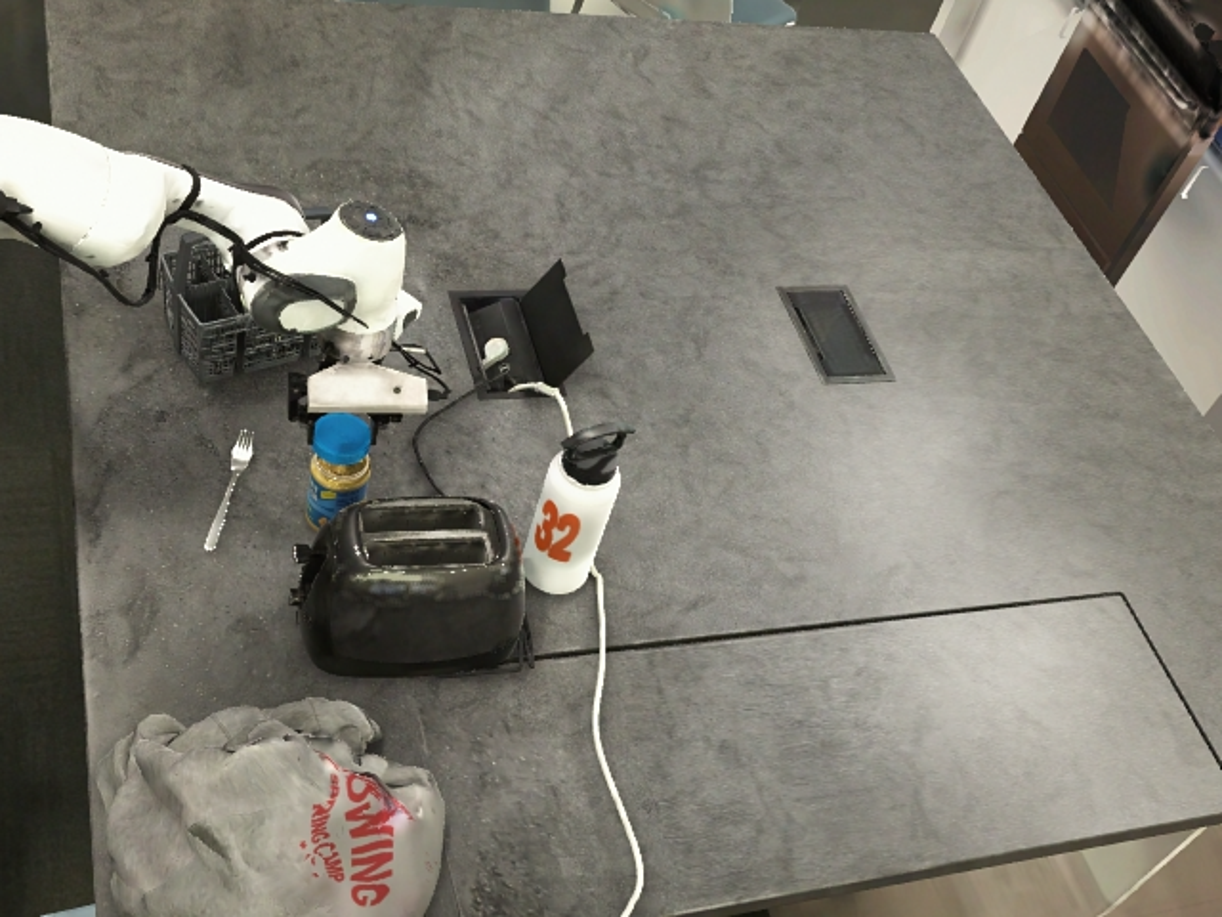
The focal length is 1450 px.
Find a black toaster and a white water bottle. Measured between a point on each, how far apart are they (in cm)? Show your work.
Black toaster: pixel (409, 604), depth: about 166.6 cm
White water bottle: pixel (569, 512), depth: about 177.7 cm
Gap across the image: about 20.8 cm
Depth gap = 177.7 - 166.6 = 11.1 cm
Distance = sqrt(gap across the image^2 + depth gap^2) = sqrt(20.8^2 + 11.1^2) = 23.6 cm
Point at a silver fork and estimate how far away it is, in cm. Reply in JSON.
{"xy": [220, 516], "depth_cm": 185.8}
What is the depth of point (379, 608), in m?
1.662
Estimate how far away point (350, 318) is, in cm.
154.0
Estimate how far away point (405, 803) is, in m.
1.584
